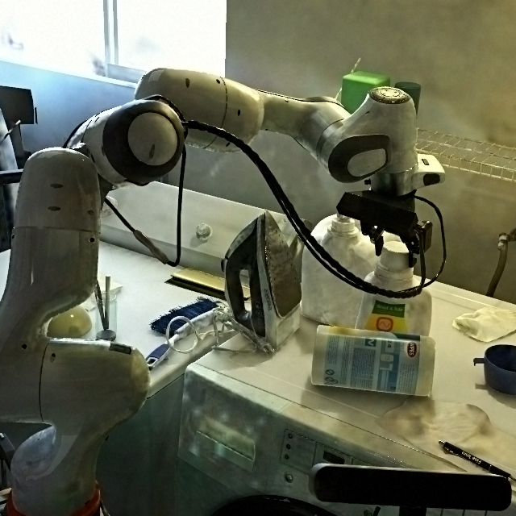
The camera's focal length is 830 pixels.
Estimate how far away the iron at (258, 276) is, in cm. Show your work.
Actual size ≈ 24.2 cm
Edge pixels: (244, 228), (280, 346)
Size in the image = √((280 - 244)² + (346 - 228)²) = 123 px
Depth = focal length × actual size / size in the image = 830 × 24.2 / 123 = 163.3 cm
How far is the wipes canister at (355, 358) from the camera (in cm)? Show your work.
Actual size ≈ 21.4 cm
Edge pixels: (312, 354), (434, 367)
Size in the image = √((434 - 312)² + (367 - 354)²) = 123 px
Depth = focal length × actual size / size in the image = 830 × 21.4 / 123 = 144.4 cm
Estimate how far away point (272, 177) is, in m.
1.18
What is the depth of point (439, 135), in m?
2.14
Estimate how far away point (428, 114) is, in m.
2.14
